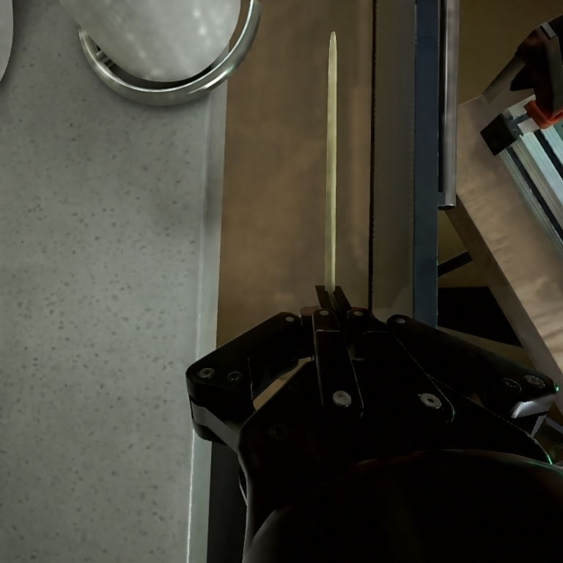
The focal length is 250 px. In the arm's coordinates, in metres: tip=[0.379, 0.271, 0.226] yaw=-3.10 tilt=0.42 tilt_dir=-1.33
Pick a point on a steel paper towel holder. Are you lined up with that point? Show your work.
Steel paper towel holder: at (242, 50)
Going straight down, the gripper lands at: (315, 295)
Gap right in the picture ~ -0.062 m
Gap up in the picture ~ 0.171 m
Picture right, in the arm's axes = (cos(yaw), sin(yaw)) = (cos(-3.10), sin(-3.10)) = (-0.999, -0.042)
Picture up, in the arm's axes = (-sin(yaw), cos(yaw)) = (0.042, -0.999)
Move = gap right * picture right + gap up * picture up = -0.062 * (-0.999, -0.042) + 0.171 * (0.042, -0.999) = (0.069, -0.168) m
Target = tip + move = (0.379, 0.271) + (0.069, -0.168) = (0.448, 0.103) m
Length of the move = sqrt(0.069**2 + (-0.168)**2) = 0.182 m
Lined up (within 0.02 m)? 0.182 >= 0.02, so no
